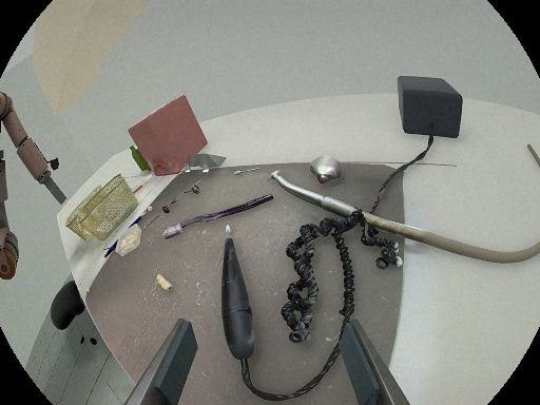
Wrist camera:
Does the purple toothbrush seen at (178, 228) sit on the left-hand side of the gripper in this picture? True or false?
true
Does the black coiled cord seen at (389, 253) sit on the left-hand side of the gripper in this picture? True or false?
false
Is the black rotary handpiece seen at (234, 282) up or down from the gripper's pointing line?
down
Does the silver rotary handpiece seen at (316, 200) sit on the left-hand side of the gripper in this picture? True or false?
false
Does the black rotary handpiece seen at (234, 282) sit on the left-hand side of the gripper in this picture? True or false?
true
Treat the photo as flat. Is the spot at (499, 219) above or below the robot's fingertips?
above
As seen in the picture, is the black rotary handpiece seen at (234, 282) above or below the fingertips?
above
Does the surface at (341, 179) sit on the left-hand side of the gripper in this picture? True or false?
false
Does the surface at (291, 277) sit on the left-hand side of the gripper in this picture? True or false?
false
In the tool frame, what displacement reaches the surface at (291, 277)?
2.3 cm to the right, 2.5 cm down, 10.7 cm forward
